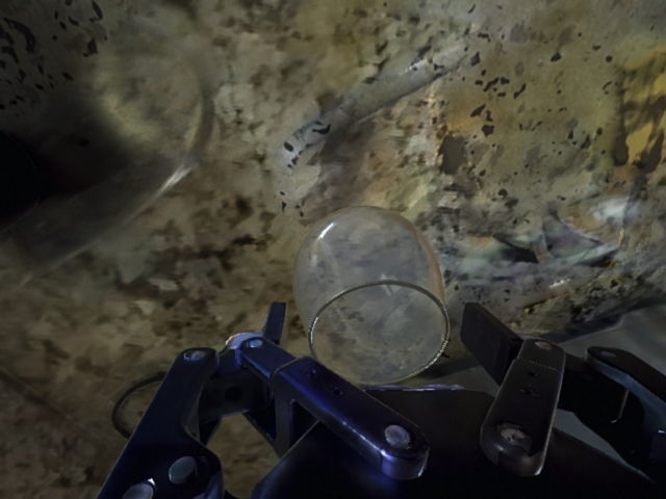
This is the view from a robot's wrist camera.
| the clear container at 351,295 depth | 23.3 centimetres |
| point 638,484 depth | 6.6 centimetres |
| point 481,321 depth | 14.2 centimetres |
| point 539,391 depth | 8.3 centimetres |
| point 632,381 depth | 9.7 centimetres |
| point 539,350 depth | 11.0 centimetres |
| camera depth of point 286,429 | 8.9 centimetres |
